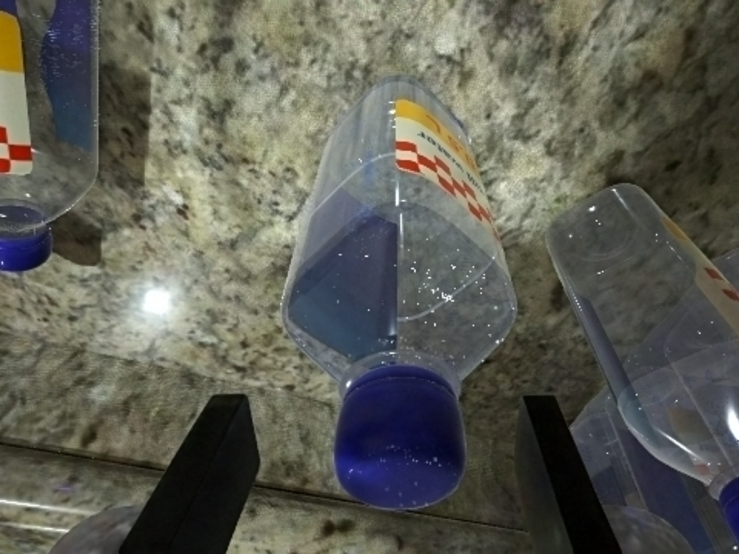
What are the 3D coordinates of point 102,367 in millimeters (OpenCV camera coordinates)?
(-189, 64, 351)

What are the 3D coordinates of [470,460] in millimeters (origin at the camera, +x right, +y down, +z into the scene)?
(87, 156, 386)

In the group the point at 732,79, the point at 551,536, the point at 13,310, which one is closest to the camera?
the point at 551,536

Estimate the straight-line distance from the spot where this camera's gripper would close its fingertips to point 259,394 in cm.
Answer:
28.6

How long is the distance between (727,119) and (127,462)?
39.9 cm

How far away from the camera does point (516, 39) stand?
8.13 inches

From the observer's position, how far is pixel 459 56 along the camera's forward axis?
213 millimetres

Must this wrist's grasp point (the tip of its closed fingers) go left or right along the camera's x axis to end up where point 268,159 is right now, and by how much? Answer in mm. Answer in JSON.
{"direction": "left", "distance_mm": 57}

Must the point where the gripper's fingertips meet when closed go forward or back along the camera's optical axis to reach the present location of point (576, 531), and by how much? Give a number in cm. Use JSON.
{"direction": "back", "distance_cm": 4.2}

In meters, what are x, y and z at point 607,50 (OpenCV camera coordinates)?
(0.111, -0.106, 0.206)

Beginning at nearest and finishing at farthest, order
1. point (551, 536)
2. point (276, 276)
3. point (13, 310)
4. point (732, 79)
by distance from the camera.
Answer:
point (551, 536), point (732, 79), point (276, 276), point (13, 310)

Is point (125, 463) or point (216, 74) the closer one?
point (216, 74)

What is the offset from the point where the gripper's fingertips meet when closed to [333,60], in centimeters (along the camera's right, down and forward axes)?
(-2.0, -13.3, 11.2)

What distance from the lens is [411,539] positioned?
31.2cm

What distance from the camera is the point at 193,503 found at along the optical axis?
0.077 metres

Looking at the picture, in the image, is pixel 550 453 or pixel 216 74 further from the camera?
pixel 216 74

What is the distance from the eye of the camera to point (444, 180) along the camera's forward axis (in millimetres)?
145

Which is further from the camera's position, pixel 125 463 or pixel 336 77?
pixel 125 463

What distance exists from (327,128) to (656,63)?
0.163 metres

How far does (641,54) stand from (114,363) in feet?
1.259

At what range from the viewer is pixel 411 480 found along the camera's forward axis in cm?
10.0

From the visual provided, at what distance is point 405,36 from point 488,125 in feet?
0.194

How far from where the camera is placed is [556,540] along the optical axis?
7.1 centimetres

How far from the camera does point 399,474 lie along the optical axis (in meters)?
0.099

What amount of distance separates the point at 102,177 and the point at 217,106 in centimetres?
8.1

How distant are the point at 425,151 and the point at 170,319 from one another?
247 millimetres

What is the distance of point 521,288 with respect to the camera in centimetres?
29.9
